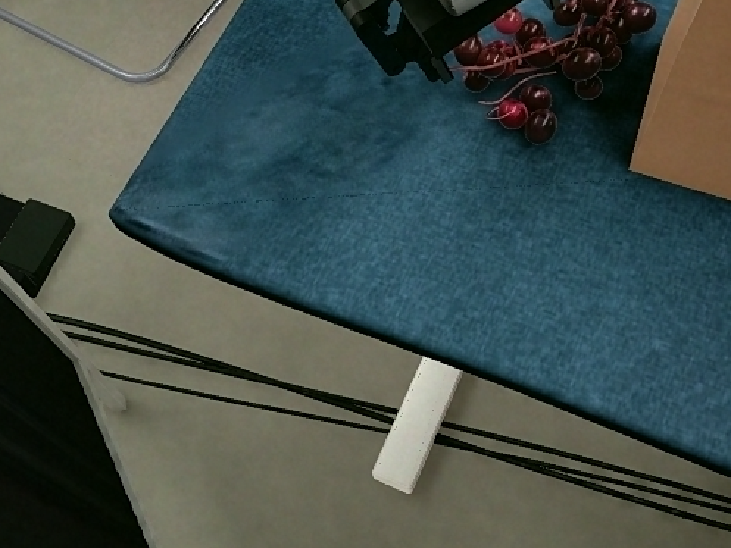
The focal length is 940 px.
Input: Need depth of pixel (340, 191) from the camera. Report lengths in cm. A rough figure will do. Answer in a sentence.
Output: Pixel (340, 191) sits about 57 centimetres away.
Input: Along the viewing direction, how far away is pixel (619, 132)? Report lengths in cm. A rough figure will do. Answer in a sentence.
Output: That's 58 centimetres.
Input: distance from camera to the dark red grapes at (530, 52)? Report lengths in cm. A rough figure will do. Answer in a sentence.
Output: Its depth is about 55 centimetres.
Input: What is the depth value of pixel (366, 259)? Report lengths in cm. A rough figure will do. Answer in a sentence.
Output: I'd estimate 55 centimetres.
